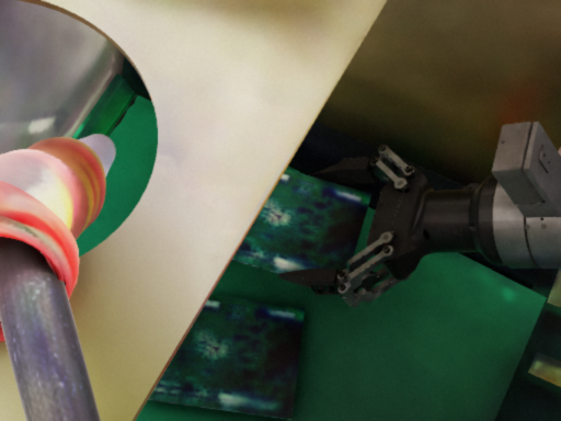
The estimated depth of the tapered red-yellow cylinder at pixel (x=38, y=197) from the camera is 55.5 cm.
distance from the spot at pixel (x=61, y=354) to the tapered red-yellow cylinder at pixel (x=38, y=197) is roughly 9.1 cm
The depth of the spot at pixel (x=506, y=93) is 90.4 cm.
